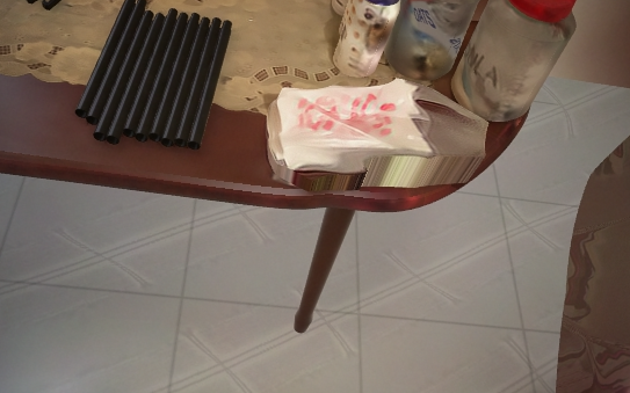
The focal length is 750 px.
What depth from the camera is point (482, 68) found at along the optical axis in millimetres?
1033

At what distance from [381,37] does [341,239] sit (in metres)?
0.427

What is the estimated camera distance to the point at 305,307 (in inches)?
60.87

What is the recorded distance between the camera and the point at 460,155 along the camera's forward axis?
37.55 inches

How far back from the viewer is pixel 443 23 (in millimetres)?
1029

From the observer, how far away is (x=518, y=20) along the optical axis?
0.967 meters

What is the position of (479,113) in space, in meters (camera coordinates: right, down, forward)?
(0.239, -0.121, 1.080)

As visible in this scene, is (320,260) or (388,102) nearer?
(388,102)

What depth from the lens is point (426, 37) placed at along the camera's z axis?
3.445 feet

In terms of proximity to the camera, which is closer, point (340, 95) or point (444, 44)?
point (340, 95)

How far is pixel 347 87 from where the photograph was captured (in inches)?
39.12

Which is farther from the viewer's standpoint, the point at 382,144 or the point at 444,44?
the point at 444,44

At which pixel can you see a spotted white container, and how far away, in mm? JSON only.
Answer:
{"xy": [368, 36], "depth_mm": 1037}

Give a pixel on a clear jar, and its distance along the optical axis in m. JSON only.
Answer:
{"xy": [412, 38], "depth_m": 1.060}

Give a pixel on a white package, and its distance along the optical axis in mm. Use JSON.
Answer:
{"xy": [379, 147], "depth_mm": 931}

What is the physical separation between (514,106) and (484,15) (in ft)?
0.460

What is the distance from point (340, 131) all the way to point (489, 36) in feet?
0.817

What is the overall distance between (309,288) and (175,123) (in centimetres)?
61.7

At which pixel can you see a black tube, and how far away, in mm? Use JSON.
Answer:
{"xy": [118, 123], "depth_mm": 943}

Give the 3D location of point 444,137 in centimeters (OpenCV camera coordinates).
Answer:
(16.7, -7.6, 96.0)

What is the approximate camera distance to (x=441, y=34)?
1.044 m
